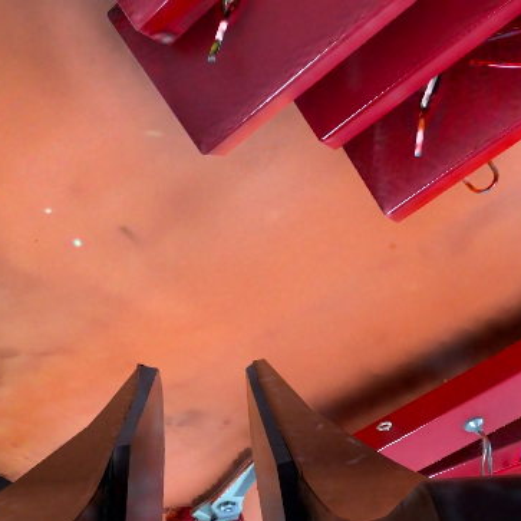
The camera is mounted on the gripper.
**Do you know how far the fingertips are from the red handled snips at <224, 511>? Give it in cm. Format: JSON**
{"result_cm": 27.6}

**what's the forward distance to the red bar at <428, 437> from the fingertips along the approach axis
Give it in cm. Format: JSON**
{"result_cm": 6.5}

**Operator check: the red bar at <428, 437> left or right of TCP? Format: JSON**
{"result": "right"}

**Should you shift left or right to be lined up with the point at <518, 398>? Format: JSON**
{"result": "right"}

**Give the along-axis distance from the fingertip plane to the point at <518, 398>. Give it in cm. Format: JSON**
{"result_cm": 7.5}

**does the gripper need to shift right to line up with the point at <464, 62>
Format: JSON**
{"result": true}

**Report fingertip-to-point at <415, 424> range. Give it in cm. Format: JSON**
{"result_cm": 20.2}

